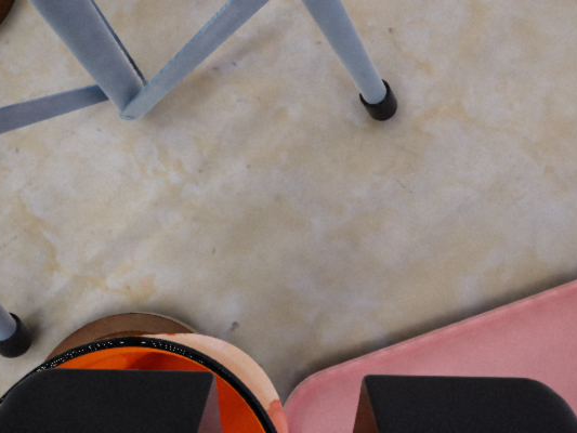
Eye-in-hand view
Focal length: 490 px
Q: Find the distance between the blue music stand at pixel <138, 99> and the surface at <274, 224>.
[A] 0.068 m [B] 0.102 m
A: B
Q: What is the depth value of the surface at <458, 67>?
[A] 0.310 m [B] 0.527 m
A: A
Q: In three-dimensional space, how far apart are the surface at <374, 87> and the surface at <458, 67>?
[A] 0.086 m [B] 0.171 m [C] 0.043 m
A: A
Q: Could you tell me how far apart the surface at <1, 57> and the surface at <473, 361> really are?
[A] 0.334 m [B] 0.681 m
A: A
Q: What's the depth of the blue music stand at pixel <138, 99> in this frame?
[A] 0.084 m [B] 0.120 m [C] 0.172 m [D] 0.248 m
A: D
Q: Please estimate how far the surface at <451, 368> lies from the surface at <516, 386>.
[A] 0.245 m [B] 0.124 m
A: A
